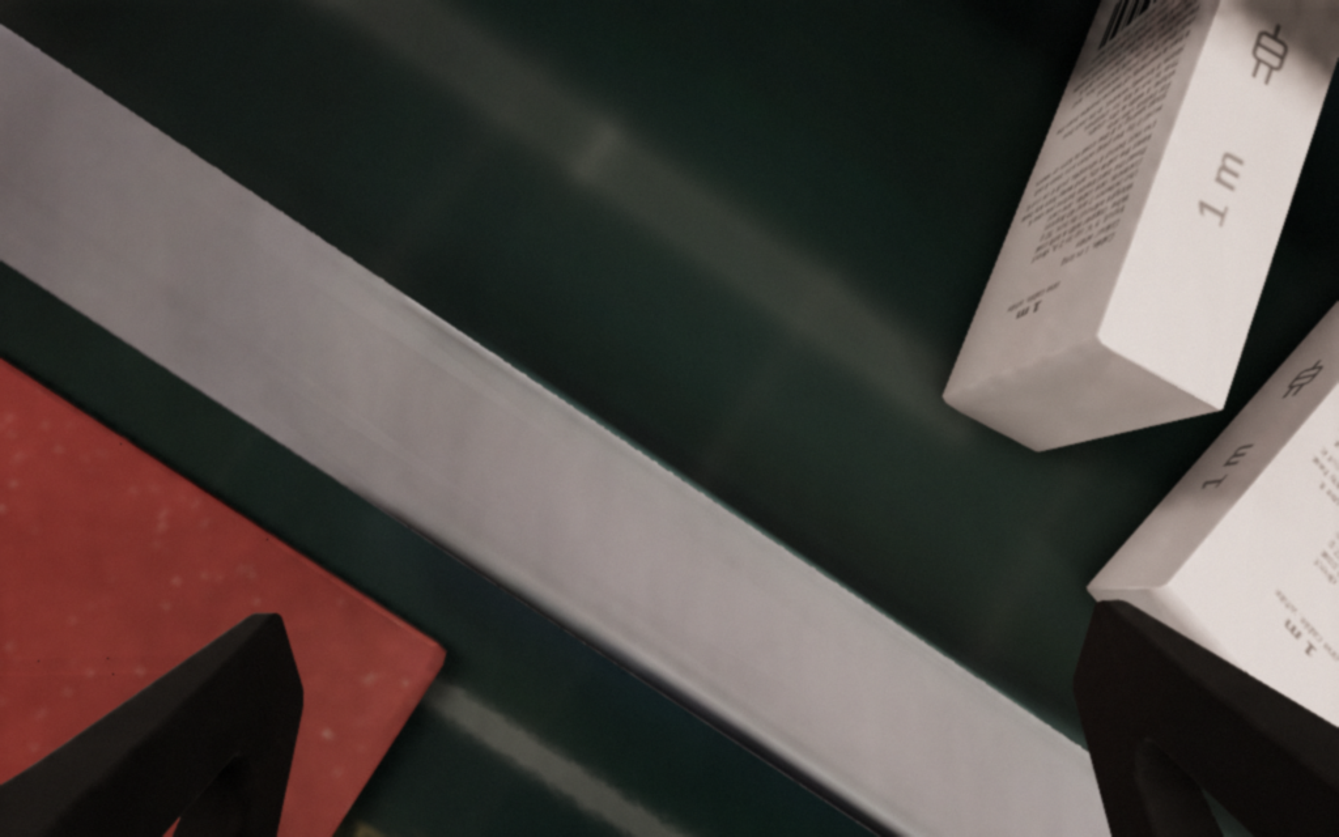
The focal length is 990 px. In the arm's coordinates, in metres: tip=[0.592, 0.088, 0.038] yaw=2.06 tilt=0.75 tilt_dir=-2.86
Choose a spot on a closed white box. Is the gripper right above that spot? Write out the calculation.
Closed white box: pixel (1136, 259)
Where the gripper would land: (592, 617)
Error right in the image ≈ 0.096 m
Error up in the image ≈ 0.066 m
Image right, in the arm's axes = (cos(yaw), sin(yaw)) = (cos(2.06), sin(2.06)) = (-0.470, 0.883)
Image up, in the arm's axes = (-sin(yaw), cos(yaw)) = (-0.883, -0.470)
Move = error right · image right + error up · image up = 0.096 · (-0.470, 0.883) + 0.066 · (-0.883, -0.470) = (-0.103, 0.054) m
Goal = tip + move = (0.592, 0.088) + (-0.103, 0.054) = (0.489, 0.142) m
Distance to move = √((-0.103)² + 0.054²) = 0.116 m
Lined up (within 0.02 m)? 0.116 ≥ 0.02, so no
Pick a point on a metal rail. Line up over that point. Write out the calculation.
Metal rail: pixel (666, 615)
Where the gripper would land: (592, 617)
Error right in the image ≈ 0.015 m
Error up in the image ≈ 0.000 m
Image right, in the arm's axes = (cos(yaw), sin(yaw)) = (cos(2.06), sin(2.06)) = (-0.470, 0.883)
Image up, in the arm's axes = (-sin(yaw), cos(yaw)) = (-0.883, -0.470)
Move = error right · image right + error up · image up = 0.015 · (-0.470, 0.883) + 0.000 · (-0.883, -0.470) = (-0.007, 0.013) m
Goal = tip + move = (0.592, 0.088) + (-0.007, 0.013) = (0.585, 0.101) m
Distance to move = √((-0.007)² + 0.013²) = 0.015 m
Lined up to begin with (within 0.02 m)? 0.015 < 0.02, so yes
